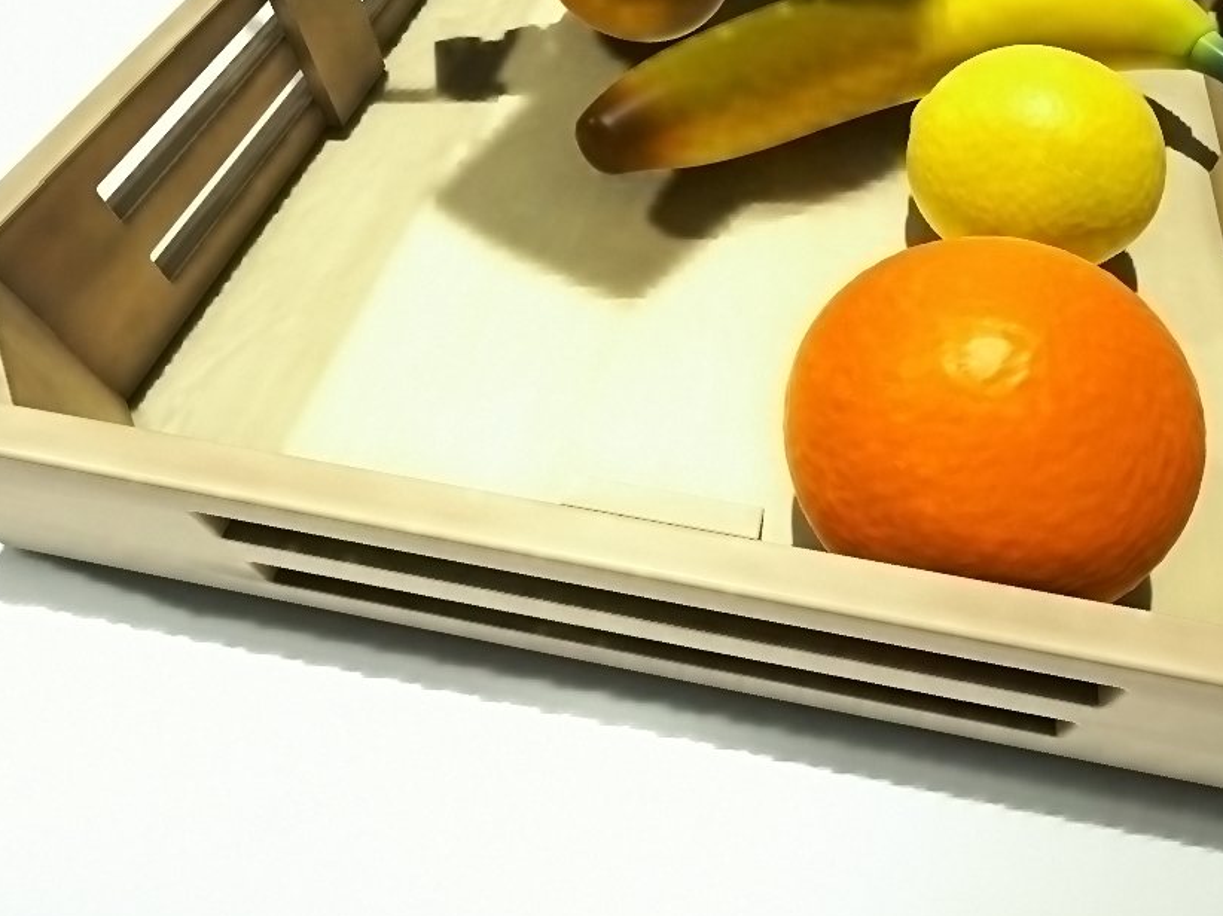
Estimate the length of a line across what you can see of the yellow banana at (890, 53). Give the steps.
Physical size ≈ 16.4 cm
Endpoints: (602, 92), (1205, 12)
Size in pixels = sqrt((1205 - 602)^2 + (92 - 12)^2) = 608 px
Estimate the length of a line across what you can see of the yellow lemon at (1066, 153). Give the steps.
Physical size ≈ 5.7 cm
Endpoints: (910, 128), (1166, 170)
Size in pixels = sqrt((1166 - 910)^2 + (170 - 128)^2) = 259 px
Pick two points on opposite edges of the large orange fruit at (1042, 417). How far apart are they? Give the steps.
Physical size ≈ 6.6 cm
Endpoints: (790, 371), (1206, 447)
Size in pixels = sqrt((1206 - 790)^2 + (447 - 371)^2) = 423 px
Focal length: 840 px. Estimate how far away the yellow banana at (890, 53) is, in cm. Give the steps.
Depth = focal length * physical size / size in pixels = 840 * 16.4 / 608 = 22.7 cm
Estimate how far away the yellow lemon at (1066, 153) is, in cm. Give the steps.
Depth = focal length * physical size / size in pixels = 840 * 5.7 / 259 = 18.5 cm
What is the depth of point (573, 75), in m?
0.27
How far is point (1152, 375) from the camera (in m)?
0.12
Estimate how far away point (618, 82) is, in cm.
21.3
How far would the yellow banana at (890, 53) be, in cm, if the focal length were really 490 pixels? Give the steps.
Depth = focal length * physical size / size in pixels = 490 * 16.4 / 608 = 13.2 cm
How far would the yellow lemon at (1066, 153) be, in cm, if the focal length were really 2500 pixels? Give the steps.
Depth = focal length * physical size / size in pixels = 2500 * 5.7 / 259 = 55.0 cm
